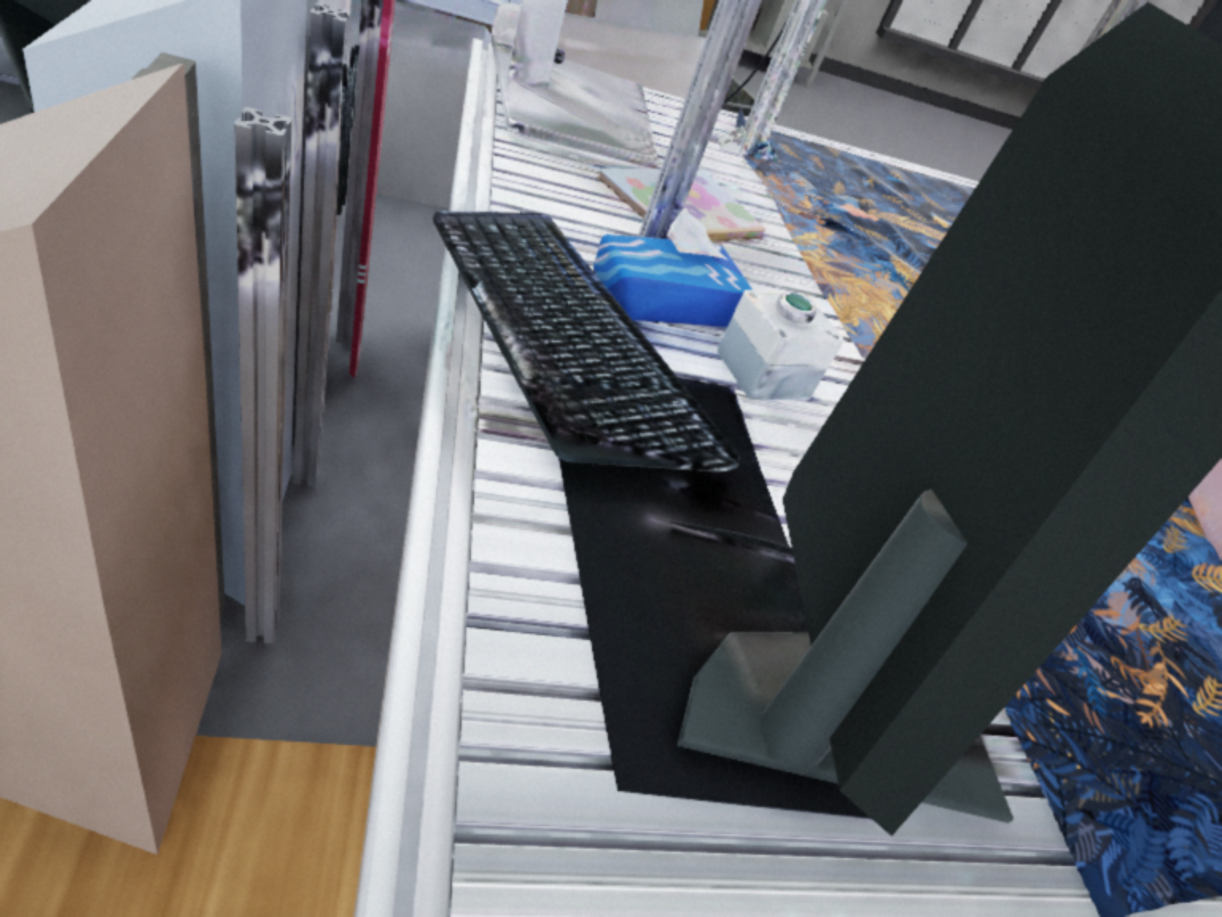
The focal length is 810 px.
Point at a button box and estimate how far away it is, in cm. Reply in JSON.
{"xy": [786, 336], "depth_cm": 68.1}
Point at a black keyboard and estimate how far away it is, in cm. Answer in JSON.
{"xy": [589, 416], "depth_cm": 59.3}
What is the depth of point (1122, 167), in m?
0.301
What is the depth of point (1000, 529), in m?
0.333
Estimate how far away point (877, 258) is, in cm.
102.1
